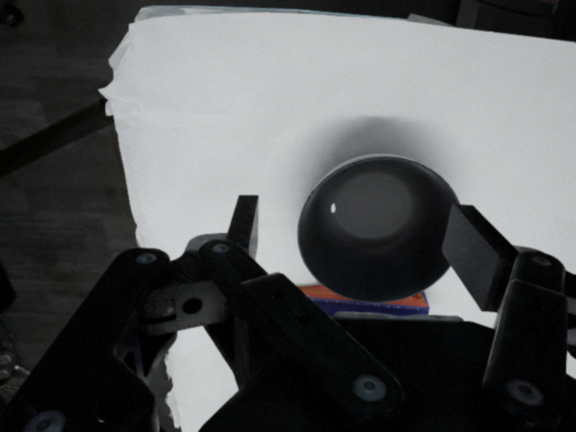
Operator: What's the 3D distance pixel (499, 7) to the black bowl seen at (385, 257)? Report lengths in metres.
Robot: Around 0.390 m, point to point.
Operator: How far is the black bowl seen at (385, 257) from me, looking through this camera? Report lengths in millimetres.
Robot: Estimated at 494 mm.
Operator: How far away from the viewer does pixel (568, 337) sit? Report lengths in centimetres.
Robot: Estimated at 11.1 cm.
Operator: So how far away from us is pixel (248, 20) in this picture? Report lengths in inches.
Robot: Its depth is about 13.7 in.
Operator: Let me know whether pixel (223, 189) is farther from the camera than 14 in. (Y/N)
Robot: Y.
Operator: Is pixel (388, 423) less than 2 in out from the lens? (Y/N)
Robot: N.
